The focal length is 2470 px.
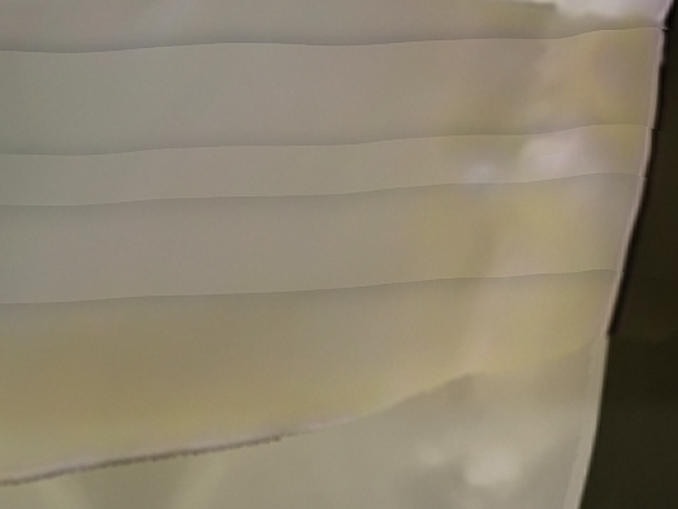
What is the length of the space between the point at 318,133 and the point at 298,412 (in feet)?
0.402

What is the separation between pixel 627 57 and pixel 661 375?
0.136m

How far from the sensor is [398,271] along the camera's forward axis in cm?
92.9

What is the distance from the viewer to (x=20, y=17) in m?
0.866

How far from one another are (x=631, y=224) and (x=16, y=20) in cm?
24.3

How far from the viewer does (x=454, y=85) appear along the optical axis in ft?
2.934

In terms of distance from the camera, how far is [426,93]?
2.937 ft

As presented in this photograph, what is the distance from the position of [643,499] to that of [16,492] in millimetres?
250

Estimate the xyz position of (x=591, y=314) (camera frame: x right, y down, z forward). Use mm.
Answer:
(97, 23, 951)

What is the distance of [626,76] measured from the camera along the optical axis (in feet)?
2.963

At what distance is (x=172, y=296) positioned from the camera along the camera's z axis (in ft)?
3.036

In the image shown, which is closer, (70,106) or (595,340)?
(70,106)

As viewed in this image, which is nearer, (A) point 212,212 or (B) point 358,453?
(A) point 212,212

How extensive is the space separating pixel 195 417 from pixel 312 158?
12.2 cm

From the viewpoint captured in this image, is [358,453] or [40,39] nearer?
[40,39]

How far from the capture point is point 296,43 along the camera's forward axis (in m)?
0.880

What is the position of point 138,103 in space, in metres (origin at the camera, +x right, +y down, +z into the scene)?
(-0.072, -0.054, 0.885)

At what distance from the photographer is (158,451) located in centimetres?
96.3

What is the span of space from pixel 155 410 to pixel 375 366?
86mm

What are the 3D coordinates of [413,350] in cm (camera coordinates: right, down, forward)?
(2.8, 3.7, 95.1)

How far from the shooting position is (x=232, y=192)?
904 millimetres
